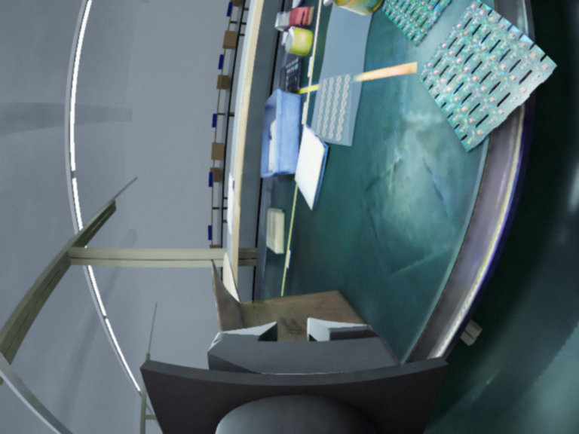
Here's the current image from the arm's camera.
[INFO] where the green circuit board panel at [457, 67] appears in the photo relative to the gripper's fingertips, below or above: above
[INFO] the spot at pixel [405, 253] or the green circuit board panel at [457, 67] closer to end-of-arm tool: spot at pixel [405, 253]
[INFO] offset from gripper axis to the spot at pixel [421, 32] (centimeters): right: 17.4 and up: 32.0
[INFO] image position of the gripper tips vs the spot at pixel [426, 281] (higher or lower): lower
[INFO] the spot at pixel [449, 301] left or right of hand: right
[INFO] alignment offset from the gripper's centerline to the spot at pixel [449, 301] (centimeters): right: 22.0 and down: 4.4
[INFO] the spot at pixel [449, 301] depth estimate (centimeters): 29.1
